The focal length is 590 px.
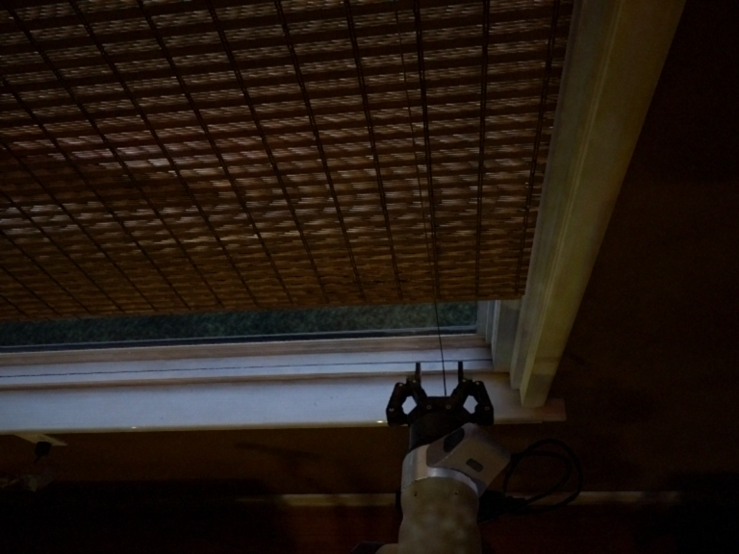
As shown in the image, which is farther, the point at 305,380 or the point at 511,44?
the point at 305,380

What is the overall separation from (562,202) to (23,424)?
114.1 cm

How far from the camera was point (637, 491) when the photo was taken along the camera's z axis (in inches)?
71.10

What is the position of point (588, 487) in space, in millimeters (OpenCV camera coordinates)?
(650, 624, 1765)

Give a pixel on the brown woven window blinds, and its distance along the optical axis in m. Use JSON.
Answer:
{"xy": [83, 237], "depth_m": 0.709}

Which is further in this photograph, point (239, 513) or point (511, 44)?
point (239, 513)

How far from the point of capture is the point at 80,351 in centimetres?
122.0

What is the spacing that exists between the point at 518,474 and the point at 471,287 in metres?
1.045

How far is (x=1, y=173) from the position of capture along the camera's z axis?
2.011 ft

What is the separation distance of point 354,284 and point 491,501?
0.321m

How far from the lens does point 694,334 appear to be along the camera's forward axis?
83.6cm

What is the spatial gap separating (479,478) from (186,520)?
1678 mm

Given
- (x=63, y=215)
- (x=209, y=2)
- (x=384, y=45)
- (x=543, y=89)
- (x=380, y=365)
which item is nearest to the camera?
(x=209, y=2)

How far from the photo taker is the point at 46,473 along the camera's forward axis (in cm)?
157.5

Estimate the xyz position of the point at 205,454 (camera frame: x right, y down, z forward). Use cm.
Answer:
(-41.2, 44.6, 149.5)

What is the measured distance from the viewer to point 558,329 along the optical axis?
790 mm

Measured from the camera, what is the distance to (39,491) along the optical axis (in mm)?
1988

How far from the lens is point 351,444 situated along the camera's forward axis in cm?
139.0
